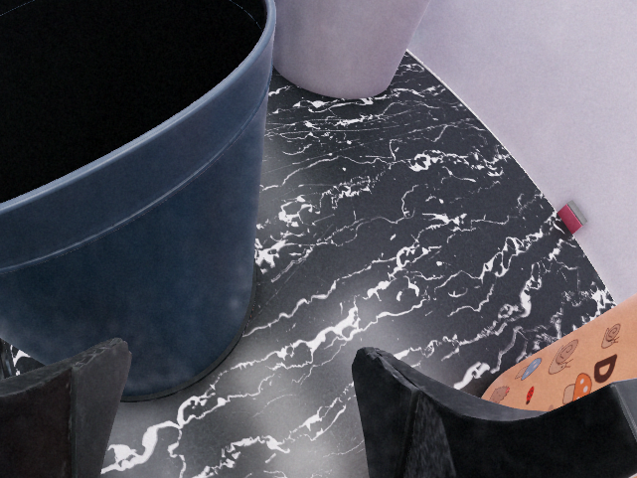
depth reading for the grey bucket located at (361,31): 43.2 centimeters.
measured distance the dark blue bucket located at (122,100) to the grey bucket located at (361,31): 29.1 centimeters.
sensor-to-dark blue bucket located at (122,100) distance: 29.2 centimeters.
camera range to pixel (134,260): 12.8 centimeters.
true distance pixel (473,50) to pixel (134,260): 63.0 centimeters.
pixel (473,50) distance to camera: 56.3 centimeters.
